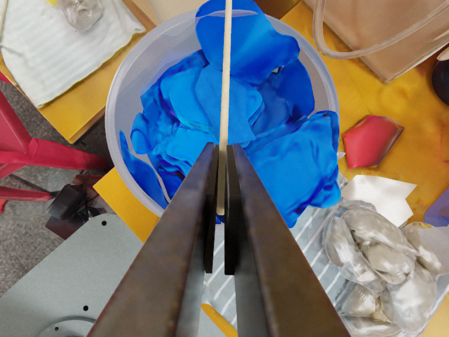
Seen from the gripper's frame, the fingertips reach the translucent plastic bowl at (127, 89) by moving 102 millimeters left, 45 millimeters up and 112 millimeters forward.
Lining the jaws up with the white flat sheet at (394, 203) requires a translation of 240 millimeters right and 99 millimeters down.
Moving straight along its axis, the tool tip reaches the level of the white flat sheet at (394, 203) after 114 millimeters.
